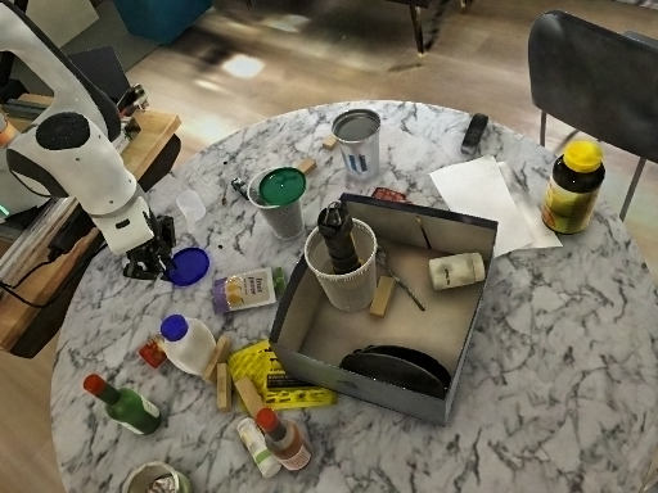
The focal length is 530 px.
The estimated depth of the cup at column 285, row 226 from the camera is 100.4 centimeters.
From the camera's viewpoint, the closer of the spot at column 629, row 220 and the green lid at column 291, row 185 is the green lid at column 291, row 185.
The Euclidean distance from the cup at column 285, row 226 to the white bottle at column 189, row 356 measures 30.1 centimeters.
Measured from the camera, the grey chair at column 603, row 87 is 128.0 centimeters away.
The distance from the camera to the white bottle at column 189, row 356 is 83.8 centimeters.
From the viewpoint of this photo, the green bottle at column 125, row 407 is 78.6 centimeters away.
